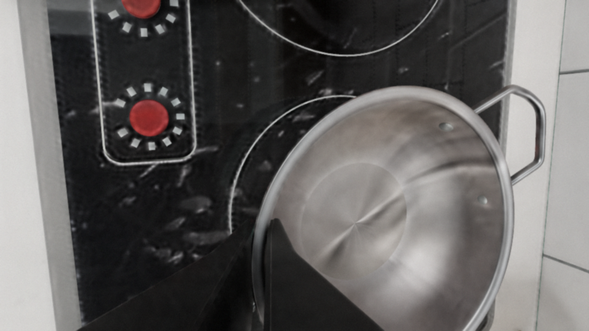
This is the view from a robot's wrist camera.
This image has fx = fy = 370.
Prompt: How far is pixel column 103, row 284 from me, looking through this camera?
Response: about 4.9 in

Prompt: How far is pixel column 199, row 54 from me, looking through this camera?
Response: about 4.9 in

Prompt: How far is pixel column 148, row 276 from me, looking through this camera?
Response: about 5.1 in

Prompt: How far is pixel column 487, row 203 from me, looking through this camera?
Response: about 5.4 in

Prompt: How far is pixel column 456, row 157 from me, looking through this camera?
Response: about 5.4 in

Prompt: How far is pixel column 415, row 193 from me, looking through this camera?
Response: about 5.9 in

